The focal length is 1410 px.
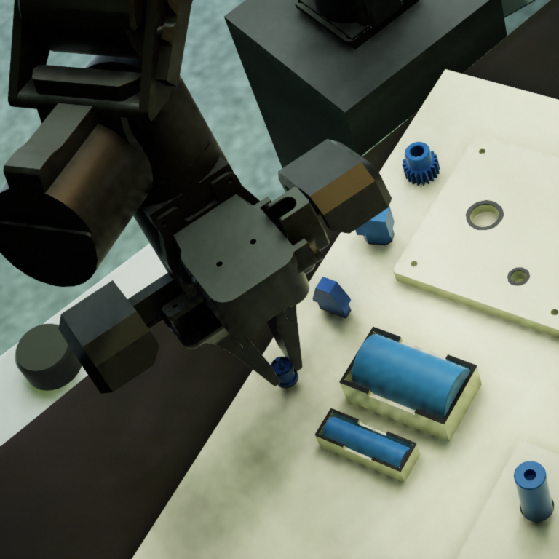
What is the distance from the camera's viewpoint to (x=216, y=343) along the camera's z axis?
0.763 meters

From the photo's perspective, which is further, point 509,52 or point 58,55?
point 58,55

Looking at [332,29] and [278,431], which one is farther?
[332,29]

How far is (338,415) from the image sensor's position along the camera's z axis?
0.786 meters

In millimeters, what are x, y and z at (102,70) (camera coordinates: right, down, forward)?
(-83, -98, 663)

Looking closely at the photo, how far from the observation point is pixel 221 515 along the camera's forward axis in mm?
781

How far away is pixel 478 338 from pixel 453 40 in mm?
254

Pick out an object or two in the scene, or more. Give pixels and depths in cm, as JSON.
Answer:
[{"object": "blue large cylinder", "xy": [410, 375], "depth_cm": 76.5}, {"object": "small blue block", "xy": [325, 295], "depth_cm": 81.9}, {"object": "blue toothed cylinder", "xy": [419, 156], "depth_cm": 87.7}, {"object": "thin blue cylinder", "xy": [396, 457], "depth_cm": 76.0}]

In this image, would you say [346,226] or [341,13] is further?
[341,13]

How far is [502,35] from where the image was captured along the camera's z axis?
3.268 feet

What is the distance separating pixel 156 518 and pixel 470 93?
0.338 meters

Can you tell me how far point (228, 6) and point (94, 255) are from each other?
5.140ft

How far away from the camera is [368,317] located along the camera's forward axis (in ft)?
2.726

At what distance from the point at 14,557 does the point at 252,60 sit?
0.411 meters

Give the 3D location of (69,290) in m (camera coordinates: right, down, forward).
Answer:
(-0.285, 0.014, 1.914)

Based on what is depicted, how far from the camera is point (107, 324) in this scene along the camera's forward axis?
732mm

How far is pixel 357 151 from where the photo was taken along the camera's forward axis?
97.1cm

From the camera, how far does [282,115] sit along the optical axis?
1061mm
